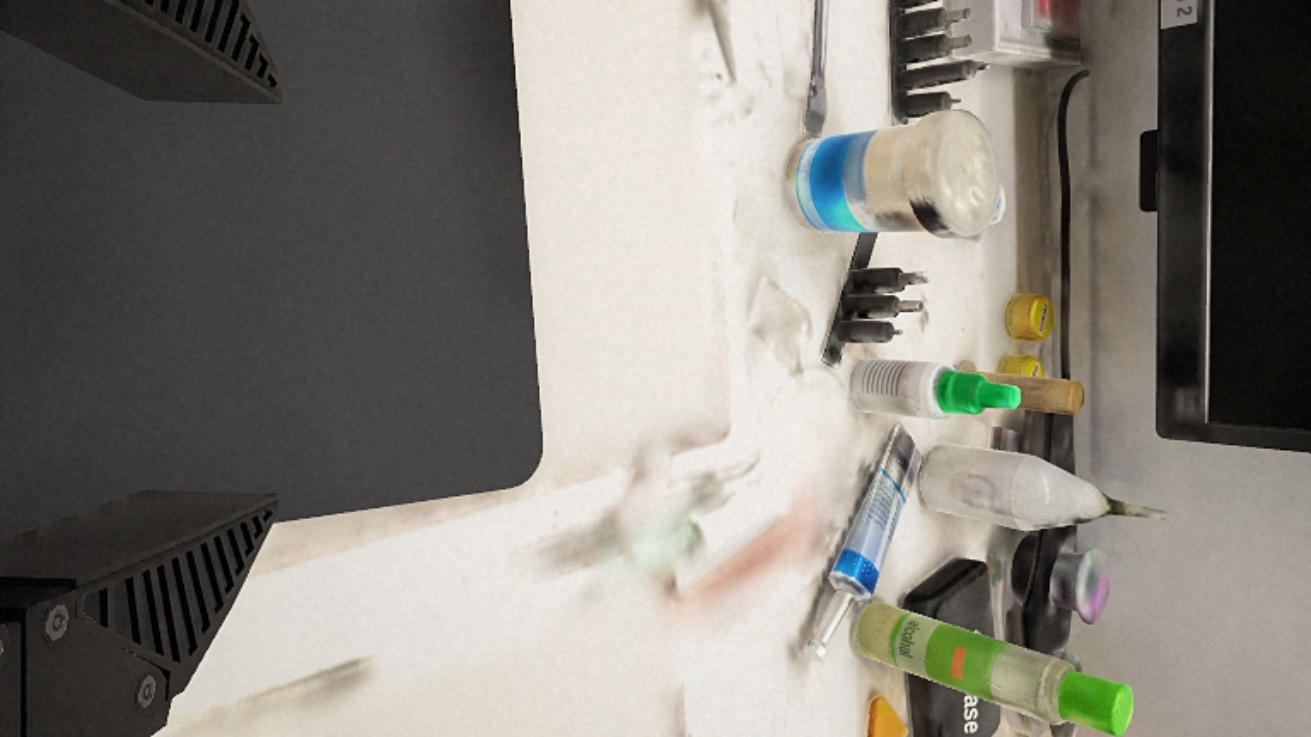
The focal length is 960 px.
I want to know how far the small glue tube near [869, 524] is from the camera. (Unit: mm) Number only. 473
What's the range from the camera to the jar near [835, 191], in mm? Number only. 415
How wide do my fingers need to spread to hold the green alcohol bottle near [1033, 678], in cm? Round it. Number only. 3
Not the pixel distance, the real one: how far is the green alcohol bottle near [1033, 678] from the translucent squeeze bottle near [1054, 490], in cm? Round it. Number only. 10
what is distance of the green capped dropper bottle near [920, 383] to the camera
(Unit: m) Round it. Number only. 0.45
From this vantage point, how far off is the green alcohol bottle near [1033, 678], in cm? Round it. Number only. 43
